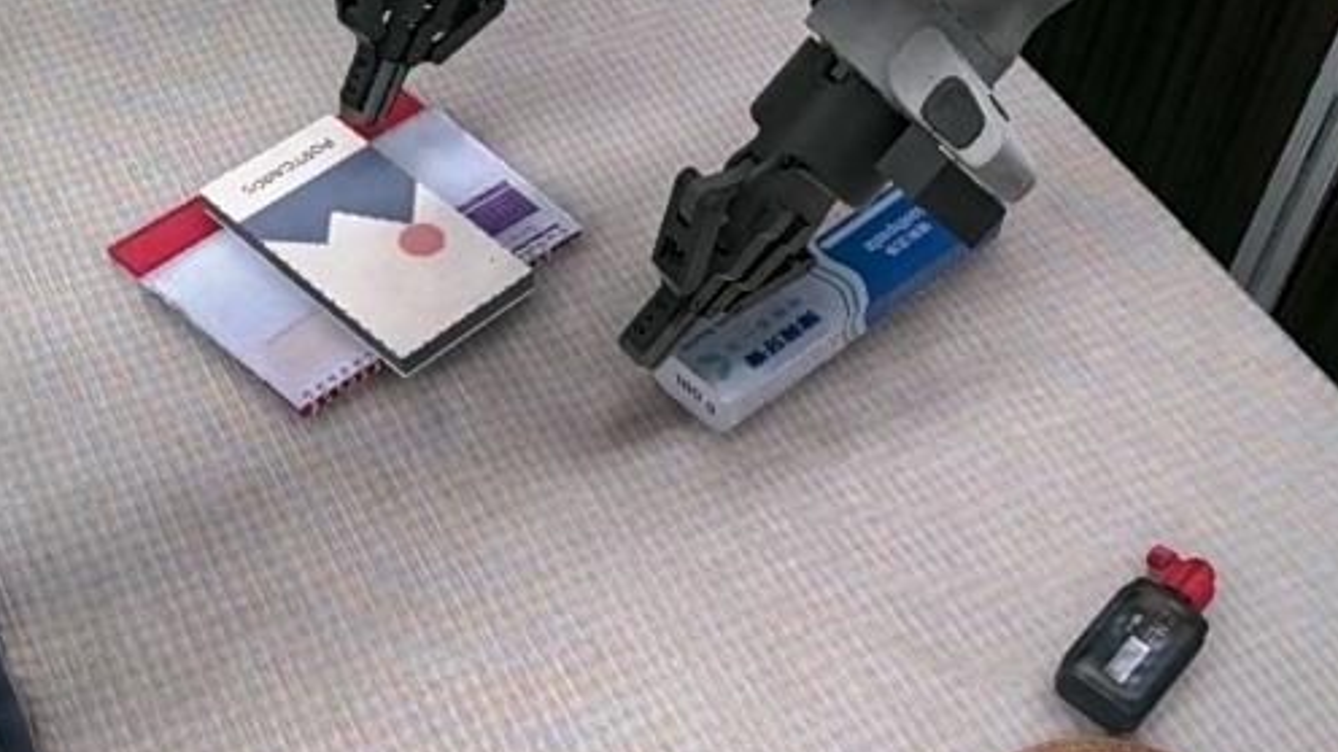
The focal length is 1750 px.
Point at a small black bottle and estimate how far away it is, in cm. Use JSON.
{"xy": [1139, 645], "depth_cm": 84.9}
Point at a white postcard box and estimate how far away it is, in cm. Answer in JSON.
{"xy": [408, 252], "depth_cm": 96.5}
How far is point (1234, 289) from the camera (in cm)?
103.7
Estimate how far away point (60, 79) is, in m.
1.063
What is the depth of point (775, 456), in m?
0.940
